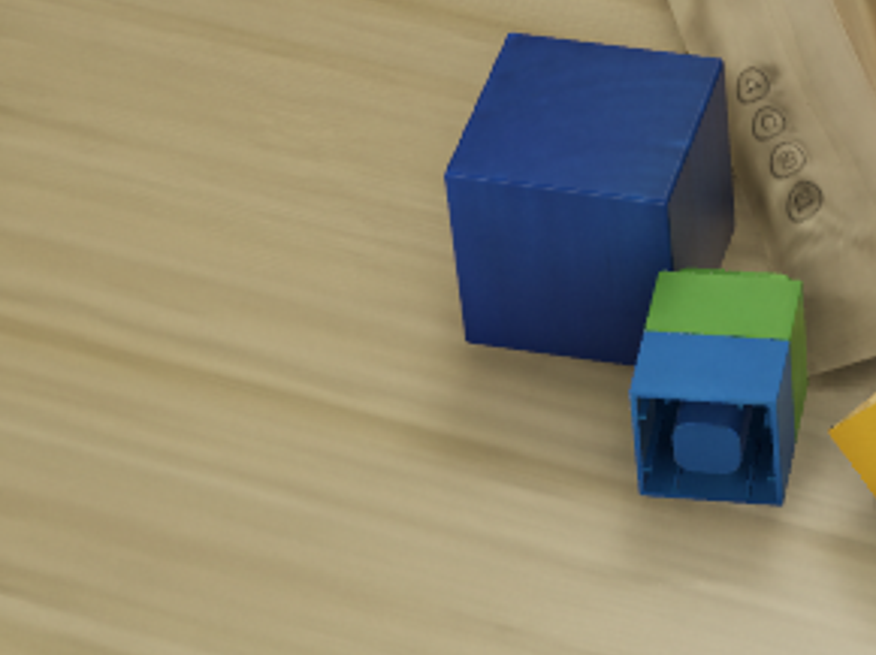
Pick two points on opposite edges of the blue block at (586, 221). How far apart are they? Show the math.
Real span ≈ 7.1 cm
Endpoints: (570, 358), (609, 45)
Span in the image = sqrt((609 - 570)^2 + (358 - 45)^2) = 315 px
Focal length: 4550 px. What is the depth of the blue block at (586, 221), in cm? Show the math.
Depth = focal length * real span / span in the image = 4550 * 7.1 / 315 = 102.6 cm
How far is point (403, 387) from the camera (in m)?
1.019
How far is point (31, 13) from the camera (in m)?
1.123
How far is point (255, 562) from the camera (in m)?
0.982
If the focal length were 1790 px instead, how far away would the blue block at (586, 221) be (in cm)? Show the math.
Depth = focal length * real span / span in the image = 1790 * 7.1 / 315 = 40.3 cm
